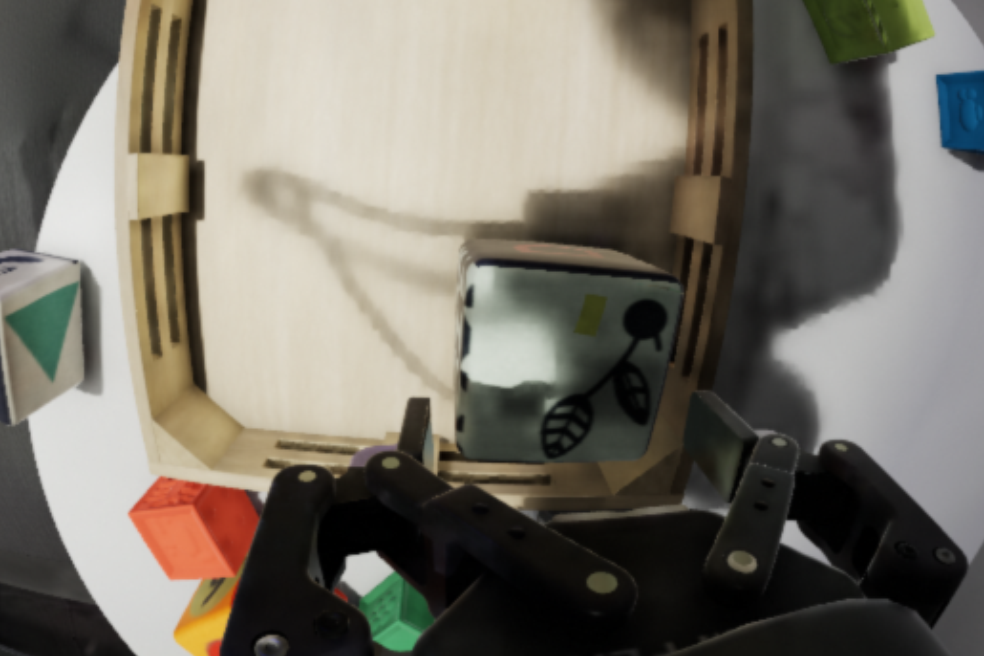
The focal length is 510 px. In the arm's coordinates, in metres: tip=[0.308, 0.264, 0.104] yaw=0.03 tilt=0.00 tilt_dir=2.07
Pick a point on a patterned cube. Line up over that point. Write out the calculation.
Patterned cube: at (577, 341)
Spot straight below the gripper: (552, 391)
Offset right in the image ≈ 0.009 m
Offset up in the image ≈ 0.019 m
Image right, in the arm's axes = (cos(yaw), sin(yaw)) = (cos(0.03), sin(0.03)) = (1.000, 0.030)
Image up, in the arm's axes = (-sin(yaw), cos(yaw)) = (-0.030, 1.000)
Move = offset right × image right + offset up × image up = 0.009 × (1.000, 0.030) + 0.019 × (-0.030, 1.000) = (0.008, 0.019) m
New position = tip + move = (0.308, 0.264) + (0.008, 0.019) = (0.316, 0.283) m
Distance to move = √(0.008² + 0.019²) = 0.021 m
Lined up before moving (within 0.02 m)? 0.021 ≥ 0.02, so no
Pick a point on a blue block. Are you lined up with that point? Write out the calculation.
Blue block: at (958, 113)
Spot straight below the gripper: (552, 391)
Offset right in the image ≈ 0.308 m
Offset up in the image ≈ 0.159 m
Image right, in the arm's axes = (cos(yaw), sin(yaw)) = (cos(0.03), sin(0.03)) = (1.000, 0.030)
Image up, in the arm's axes = (-sin(yaw), cos(yaw)) = (-0.030, 1.000)
Move = offset right × image right + offset up × image up = 0.308 × (1.000, 0.030) + 0.159 × (-0.030, 1.000) = (0.303, 0.168) m
New position = tip + move = (0.308, 0.264) + (0.303, 0.168) = (0.611, 0.432) m
Distance to move = √(0.303² + 0.168²) = 0.346 m
Lined up (within 0.02 m)? 0.346 ≥ 0.02, so no
